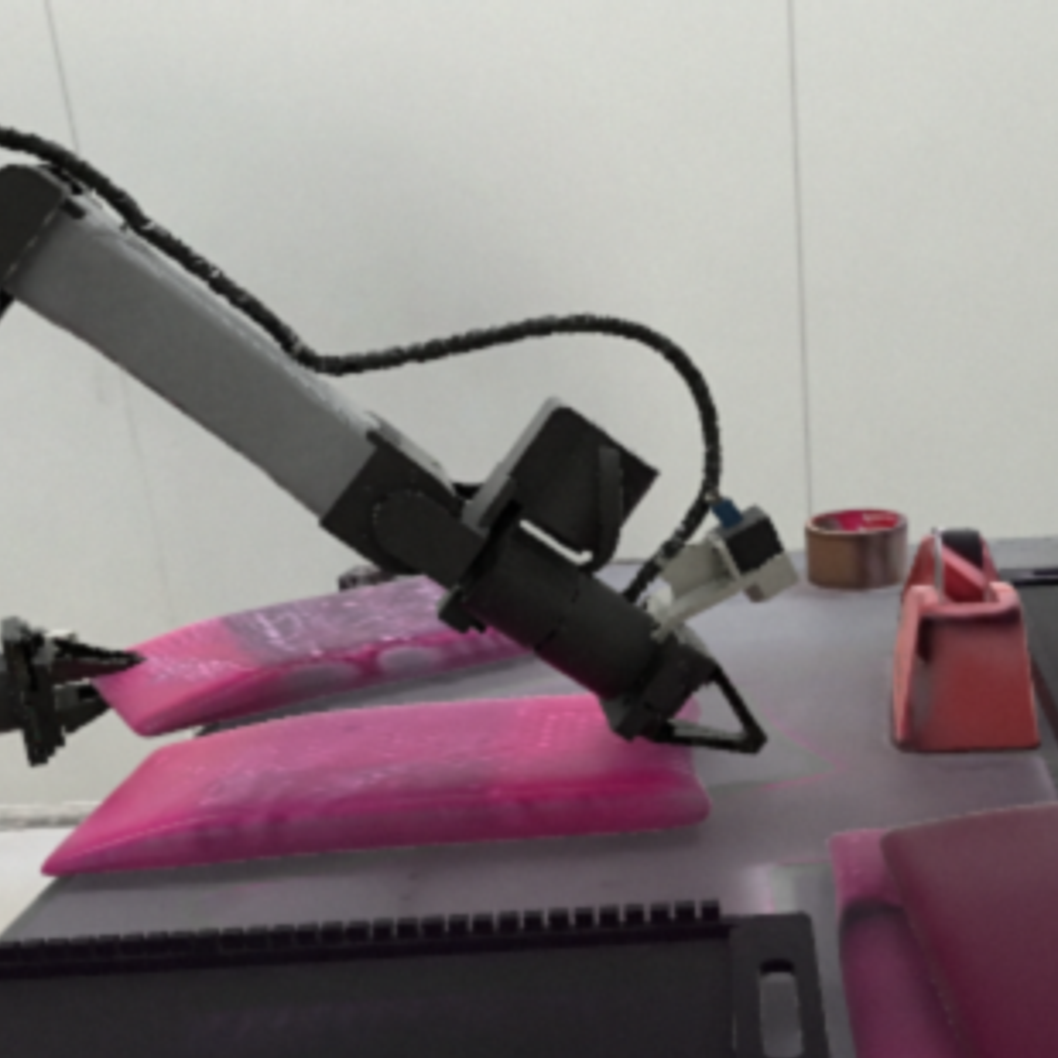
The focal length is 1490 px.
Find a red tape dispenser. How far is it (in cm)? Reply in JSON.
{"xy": [970, 676], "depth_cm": 91.4}
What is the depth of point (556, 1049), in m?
0.610
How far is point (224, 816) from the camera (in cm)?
83.3
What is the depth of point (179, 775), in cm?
90.6
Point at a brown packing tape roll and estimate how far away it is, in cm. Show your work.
Location: (864, 556)
Edges: (805, 551), (907, 551)
Size in the image = 907 - 805 = 102 px
True size ≈ 8.7 cm
Distance from the camera = focal length × true size / size in the image = 1490 × 8.7 / 102 = 127.1 cm
